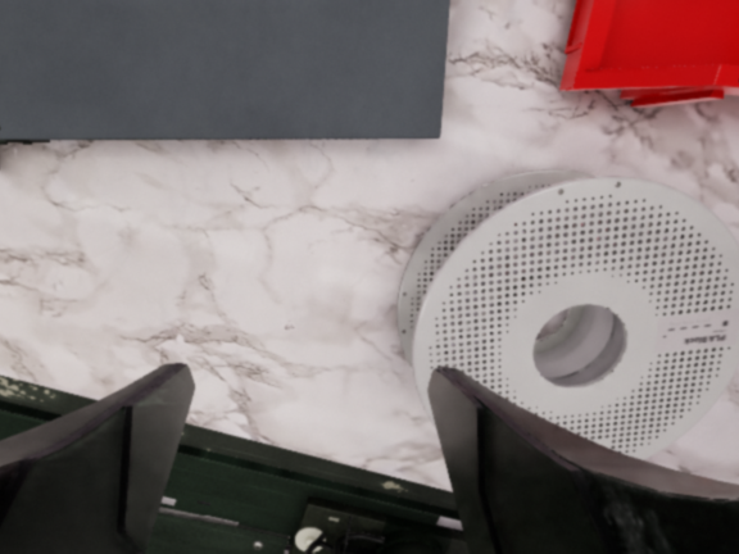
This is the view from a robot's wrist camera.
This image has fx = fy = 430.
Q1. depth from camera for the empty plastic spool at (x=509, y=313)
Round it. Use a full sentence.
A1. The estimated depth of the empty plastic spool at (x=509, y=313) from the camera is 26 cm.

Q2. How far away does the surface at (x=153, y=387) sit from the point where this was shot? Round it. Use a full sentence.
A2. The surface at (x=153, y=387) has a depth from the camera of 11 cm.

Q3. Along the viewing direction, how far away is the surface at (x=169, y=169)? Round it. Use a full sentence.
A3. Judging by eye, the surface at (x=169, y=169) is 28 cm from the camera.

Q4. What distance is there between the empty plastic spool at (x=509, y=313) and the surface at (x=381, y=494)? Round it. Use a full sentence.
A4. distance from the empty plastic spool at (x=509, y=313) to the surface at (x=381, y=494) is roughly 23 cm

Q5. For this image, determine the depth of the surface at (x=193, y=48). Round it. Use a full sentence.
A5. In camera coordinates, the surface at (x=193, y=48) has a depth of 22 cm.

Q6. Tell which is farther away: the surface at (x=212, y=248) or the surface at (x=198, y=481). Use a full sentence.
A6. Between the surface at (x=198, y=481) and the surface at (x=212, y=248), the one that lies farther from the camera is the surface at (x=198, y=481).

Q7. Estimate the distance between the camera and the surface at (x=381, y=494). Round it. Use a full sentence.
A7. Looking through the camera, the surface at (x=381, y=494) is about 39 cm away.

